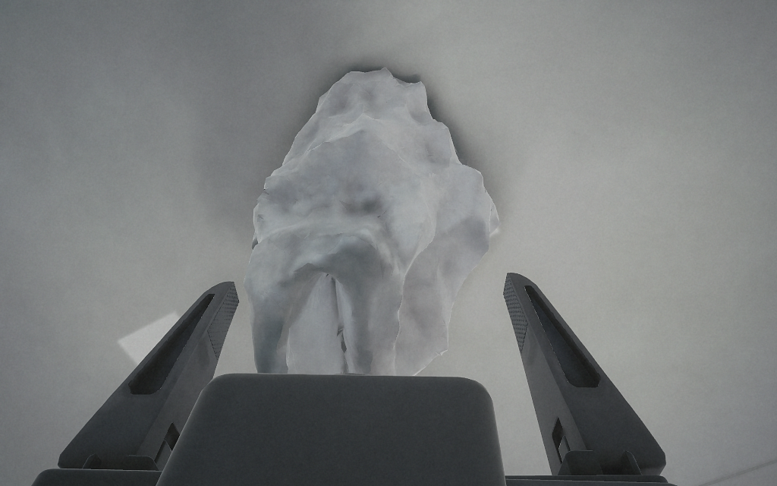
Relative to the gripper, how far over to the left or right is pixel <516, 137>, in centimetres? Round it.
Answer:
right 6
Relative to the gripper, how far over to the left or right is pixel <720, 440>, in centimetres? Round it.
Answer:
right 19
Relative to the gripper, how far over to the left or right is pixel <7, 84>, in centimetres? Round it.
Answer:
left 15
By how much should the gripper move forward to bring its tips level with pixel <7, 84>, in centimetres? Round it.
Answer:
7
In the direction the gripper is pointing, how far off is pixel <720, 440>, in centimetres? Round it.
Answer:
2
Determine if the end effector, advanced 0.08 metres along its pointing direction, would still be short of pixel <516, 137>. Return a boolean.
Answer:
False
